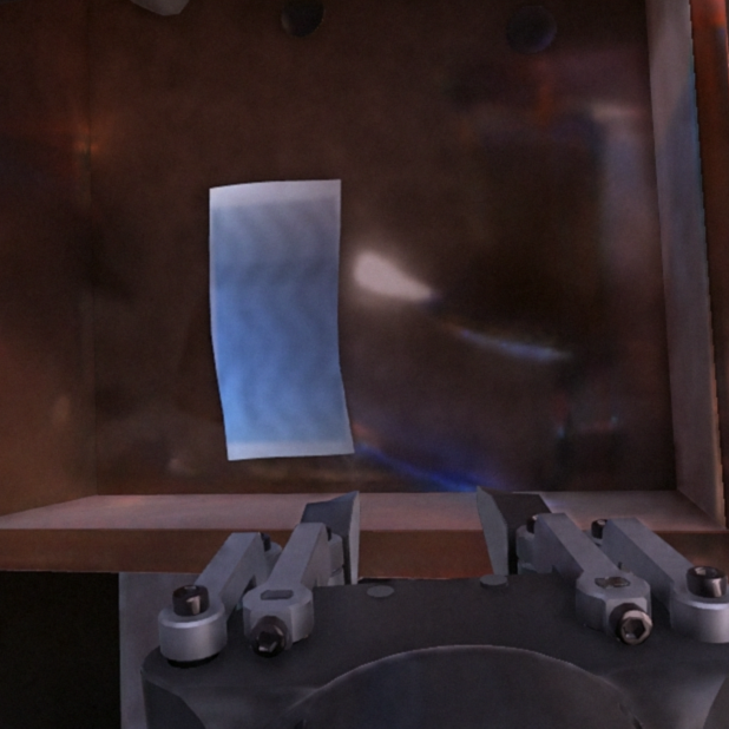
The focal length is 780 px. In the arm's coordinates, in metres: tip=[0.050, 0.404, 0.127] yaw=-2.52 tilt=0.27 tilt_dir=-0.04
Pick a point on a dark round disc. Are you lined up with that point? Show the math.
Dark round disc: pixel (526, 28)
Spot straight below the gripper: (476, 454)
Error right in the image ≈ 0.038 m
Error up in the image ≈ 0.211 m
Image right, in the arm's axes = (cos(yaw), sin(yaw)) = (cos(-2.52), sin(-2.52)) = (-0.813, -0.582)
Image up, in the arm's axes = (-sin(yaw), cos(yaw)) = (0.582, -0.813)
Move = error right × image right + error up × image up = 0.038 × (-0.813, -0.582) + 0.211 × (0.582, -0.813) = (0.092, -0.194) m
New position = tip + move = (0.050, 0.404) + (0.092, -0.194) = (0.142, 0.210) m
Distance to move = √(0.092² + (-0.194)²) = 0.215 m
Lined up (within 0.02 m)? 0.215 ≥ 0.02, so no
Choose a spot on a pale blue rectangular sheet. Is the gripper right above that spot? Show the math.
Pale blue rectangular sheet: pixel (299, 389)
Spot straight below the gripper: (476, 454)
Error right in the image ≈ -0.089 m
Error up in the image ≈ 0.037 m
Image right, in the arm's axes = (cos(yaw), sin(yaw)) = (cos(-2.52), sin(-2.52)) = (-0.813, -0.582)
Image up, in the arm's axes = (-sin(yaw), cos(yaw)) = (0.582, -0.813)
Move = error right × image right + error up × image up = -0.089 × (-0.813, -0.582) + 0.037 × (0.582, -0.813) = (0.094, 0.022) m
New position = tip + move = (0.050, 0.404) + (0.094, 0.022) = (0.144, 0.426) m
Distance to move = √(0.094² + 0.022²) = 0.097 m
Lined up (within 0.02 m)? 0.097 ≥ 0.02, so no
